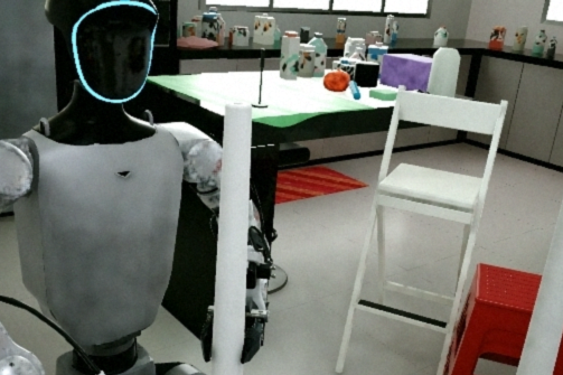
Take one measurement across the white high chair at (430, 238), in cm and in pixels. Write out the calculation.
Real size ≈ 36.2 cm
Endpoints: (368, 224), (473, 248)
Size in the image = sqrt((473 - 368)^2 + (248 - 224)^2) = 108 px
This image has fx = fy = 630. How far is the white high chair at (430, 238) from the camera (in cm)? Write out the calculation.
Depth = focal length * real size / size in the image = 630 * 36.2 / 108 = 211.2 cm
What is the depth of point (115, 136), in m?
0.798
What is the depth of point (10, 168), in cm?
70.7
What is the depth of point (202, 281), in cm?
229.9
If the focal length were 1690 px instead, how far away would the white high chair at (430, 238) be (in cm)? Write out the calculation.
Depth = focal length * real size / size in the image = 1690 * 36.2 / 108 = 566.5 cm
